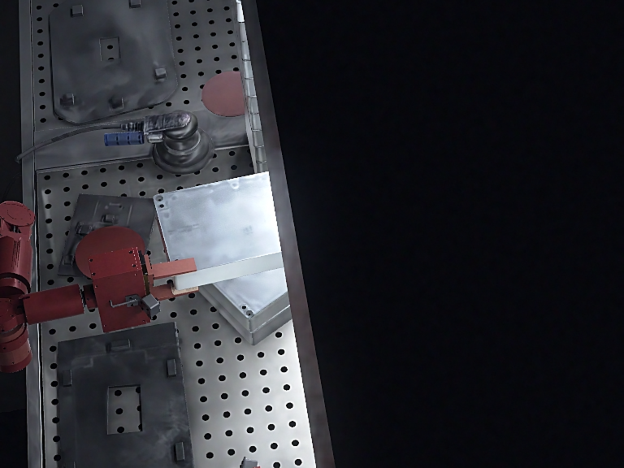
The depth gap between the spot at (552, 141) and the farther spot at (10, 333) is 0.76 m.
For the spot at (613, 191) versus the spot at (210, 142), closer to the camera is the spot at (613, 191).
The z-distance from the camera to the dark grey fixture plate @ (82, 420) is 2.28 m.
